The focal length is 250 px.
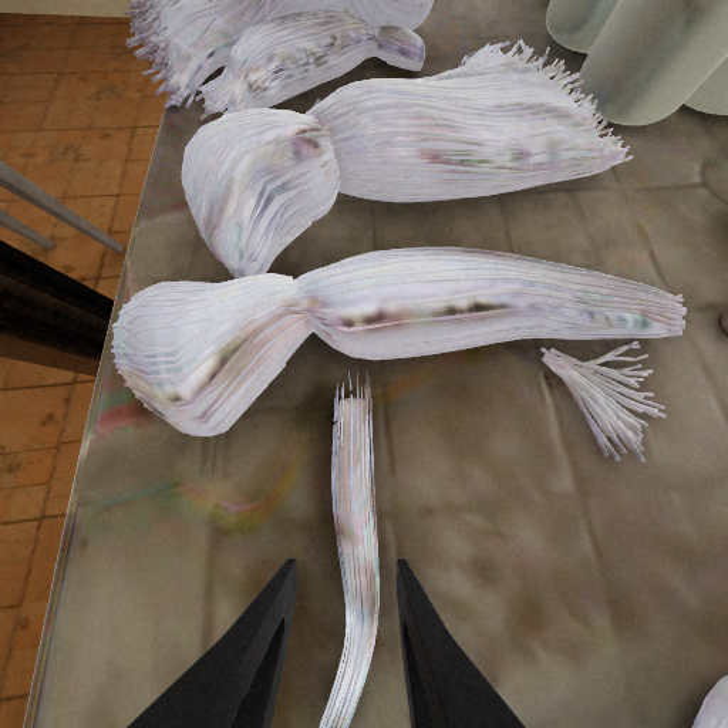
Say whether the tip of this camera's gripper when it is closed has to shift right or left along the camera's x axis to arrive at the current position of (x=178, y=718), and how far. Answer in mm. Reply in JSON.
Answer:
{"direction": "left", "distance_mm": 25}

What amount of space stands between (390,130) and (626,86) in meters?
0.190

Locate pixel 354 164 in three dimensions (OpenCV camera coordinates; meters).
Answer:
(-0.004, -0.097, 0.120)

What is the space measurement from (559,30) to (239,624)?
0.415 metres

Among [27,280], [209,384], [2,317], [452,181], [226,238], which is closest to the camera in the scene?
[209,384]

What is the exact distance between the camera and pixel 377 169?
0.123 meters

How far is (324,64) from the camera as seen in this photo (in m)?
0.176

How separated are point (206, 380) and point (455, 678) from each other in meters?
0.102

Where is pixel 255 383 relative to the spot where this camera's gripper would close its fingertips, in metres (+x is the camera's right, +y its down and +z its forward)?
(-0.038, -0.069, 0.009)

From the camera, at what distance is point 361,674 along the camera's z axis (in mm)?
92

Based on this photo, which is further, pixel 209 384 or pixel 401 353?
pixel 401 353

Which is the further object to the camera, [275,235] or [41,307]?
[41,307]

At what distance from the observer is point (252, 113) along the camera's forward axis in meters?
0.106

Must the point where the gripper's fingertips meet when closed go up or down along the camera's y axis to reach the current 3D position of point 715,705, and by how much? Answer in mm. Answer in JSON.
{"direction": "down", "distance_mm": 44}

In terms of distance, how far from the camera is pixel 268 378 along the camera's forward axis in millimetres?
107

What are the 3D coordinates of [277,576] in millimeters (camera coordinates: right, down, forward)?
(-27, 68, 79)

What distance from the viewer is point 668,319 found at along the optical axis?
123mm

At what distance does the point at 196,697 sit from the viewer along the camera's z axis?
45 mm

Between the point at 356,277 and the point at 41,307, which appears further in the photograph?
the point at 41,307

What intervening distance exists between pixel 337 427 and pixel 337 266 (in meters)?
0.073

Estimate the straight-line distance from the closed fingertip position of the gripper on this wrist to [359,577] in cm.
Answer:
0.8

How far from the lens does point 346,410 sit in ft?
0.381

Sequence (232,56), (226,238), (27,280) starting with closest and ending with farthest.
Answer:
(226,238), (232,56), (27,280)

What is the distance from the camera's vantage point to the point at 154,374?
8.8cm

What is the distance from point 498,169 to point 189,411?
18.9 centimetres

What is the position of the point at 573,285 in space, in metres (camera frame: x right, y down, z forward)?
(0.098, -0.037, 0.115)

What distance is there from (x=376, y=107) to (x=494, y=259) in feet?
0.282
